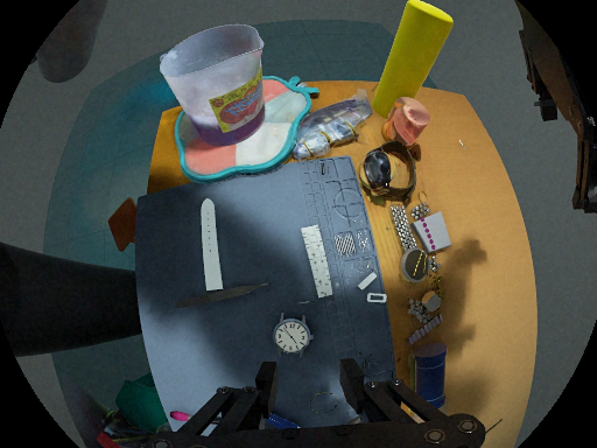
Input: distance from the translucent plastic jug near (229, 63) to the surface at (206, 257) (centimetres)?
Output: 18.5
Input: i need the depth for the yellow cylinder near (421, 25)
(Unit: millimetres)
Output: 117
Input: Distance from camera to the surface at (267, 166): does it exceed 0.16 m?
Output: yep
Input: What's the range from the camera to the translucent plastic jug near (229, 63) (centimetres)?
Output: 13.7
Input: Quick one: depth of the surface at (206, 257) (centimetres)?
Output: 20.9
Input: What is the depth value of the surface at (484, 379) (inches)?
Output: 6.5
